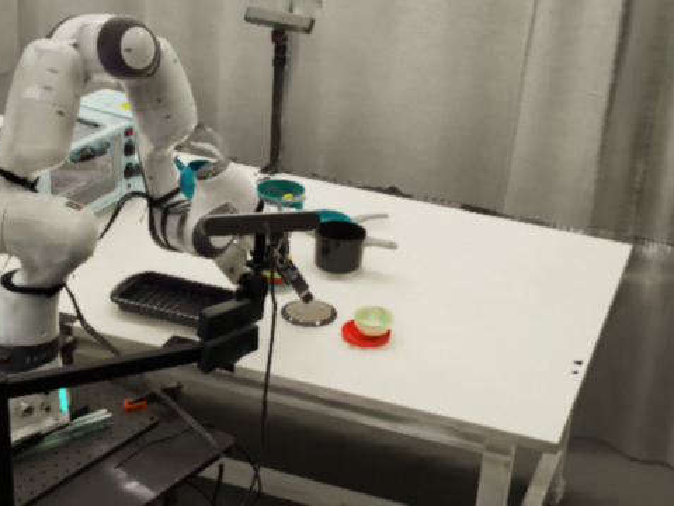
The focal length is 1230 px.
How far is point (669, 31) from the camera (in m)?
3.08
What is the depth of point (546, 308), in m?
2.63
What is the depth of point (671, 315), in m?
3.32
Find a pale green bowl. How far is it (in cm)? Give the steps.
Location: (369, 315)
Opposite edges: (355, 321), (393, 321)
Apparent size = 393 - 355 = 38 px
True size ~ 7.5 cm
Distance = focal length * true size / apparent size = 1230 * 7.5 / 38 = 242.8 cm
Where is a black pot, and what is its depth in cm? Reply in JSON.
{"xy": [343, 246], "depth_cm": 263.1}
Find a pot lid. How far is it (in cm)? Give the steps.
Location: (299, 314)
Opposite edges: (281, 313), (337, 313)
Apparent size = 337 - 281 = 56 px
True size ~ 11.2 cm
Distance = focal length * true size / apparent size = 1230 * 11.2 / 56 = 246.0 cm
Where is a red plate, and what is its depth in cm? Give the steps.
Location: (350, 328)
Opposite edges: (341, 329), (387, 341)
Apparent size = sqrt((387 - 341)**2 + (341 - 329)**2) = 48 px
True size ~ 9.7 cm
Distance = focal length * true size / apparent size = 1230 * 9.7 / 48 = 248.6 cm
